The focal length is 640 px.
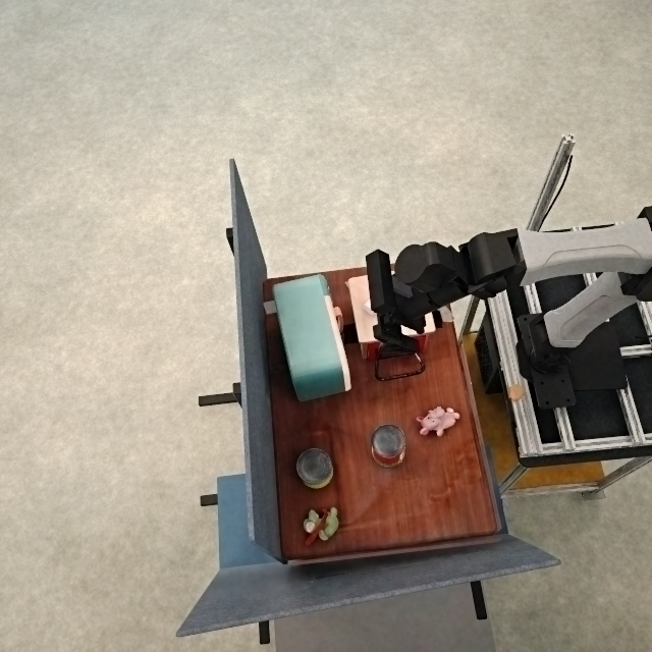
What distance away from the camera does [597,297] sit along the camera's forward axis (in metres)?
1.012

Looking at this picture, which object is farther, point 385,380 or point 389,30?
point 389,30

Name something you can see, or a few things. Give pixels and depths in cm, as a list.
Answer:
- green plush toy [314,528]: 117.2 cm
- teal toy microwave [314,361]: 116.3 cm
- pink pig plush [436,416]: 122.5 cm

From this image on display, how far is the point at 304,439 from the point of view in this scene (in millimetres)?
1257

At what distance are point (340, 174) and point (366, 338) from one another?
1256mm

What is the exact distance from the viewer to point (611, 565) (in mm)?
1730

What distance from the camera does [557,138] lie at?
2.346 m

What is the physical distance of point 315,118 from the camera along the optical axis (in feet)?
8.077

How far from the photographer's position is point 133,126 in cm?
250.6

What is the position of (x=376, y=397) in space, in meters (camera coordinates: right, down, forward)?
(0.101, 0.144, 1.284)

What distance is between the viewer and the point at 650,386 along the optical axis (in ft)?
4.231

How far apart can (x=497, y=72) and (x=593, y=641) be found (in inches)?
78.55

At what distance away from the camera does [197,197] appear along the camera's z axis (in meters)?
2.342

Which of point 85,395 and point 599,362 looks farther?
point 85,395

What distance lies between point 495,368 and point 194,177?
136.8 cm

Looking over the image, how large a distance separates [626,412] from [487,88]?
1.643 metres

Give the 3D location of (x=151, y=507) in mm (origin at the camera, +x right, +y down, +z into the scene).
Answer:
(-514, 535, 1878)

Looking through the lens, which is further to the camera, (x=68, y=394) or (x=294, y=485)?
(x=68, y=394)
